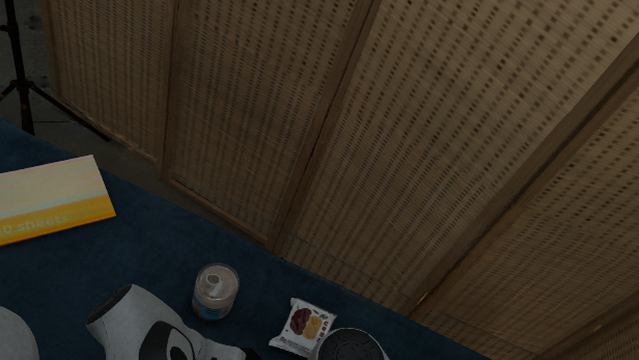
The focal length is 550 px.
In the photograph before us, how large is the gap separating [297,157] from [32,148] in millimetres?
719

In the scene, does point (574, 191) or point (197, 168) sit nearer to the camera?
point (574, 191)

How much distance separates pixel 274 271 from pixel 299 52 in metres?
0.58

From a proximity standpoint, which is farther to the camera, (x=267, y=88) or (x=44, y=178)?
(x=267, y=88)

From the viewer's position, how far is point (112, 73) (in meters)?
1.84

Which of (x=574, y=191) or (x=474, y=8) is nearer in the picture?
(x=474, y=8)

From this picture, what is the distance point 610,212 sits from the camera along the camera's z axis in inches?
44.99

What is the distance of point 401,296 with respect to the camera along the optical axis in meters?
1.57

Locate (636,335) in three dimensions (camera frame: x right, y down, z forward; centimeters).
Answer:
(81.2, 39.9, 136.7)

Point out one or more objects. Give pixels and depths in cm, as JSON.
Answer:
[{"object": "black tripod", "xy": [25, 106], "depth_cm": 168.5}, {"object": "white snack packet", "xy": [300, 333], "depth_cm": 96.9}, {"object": "jar", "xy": [224, 312], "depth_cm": 94.7}]

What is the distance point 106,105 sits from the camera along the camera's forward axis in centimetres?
197.9

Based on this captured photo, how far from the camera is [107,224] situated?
1026 mm

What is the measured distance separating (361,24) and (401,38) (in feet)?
0.36

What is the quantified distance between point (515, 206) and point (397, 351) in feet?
1.31

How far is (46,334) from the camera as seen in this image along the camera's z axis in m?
0.88

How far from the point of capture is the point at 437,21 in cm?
107.8

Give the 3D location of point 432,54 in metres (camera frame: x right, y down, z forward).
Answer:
(0.234, -0.261, 1.123)

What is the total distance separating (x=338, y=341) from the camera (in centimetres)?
56.6
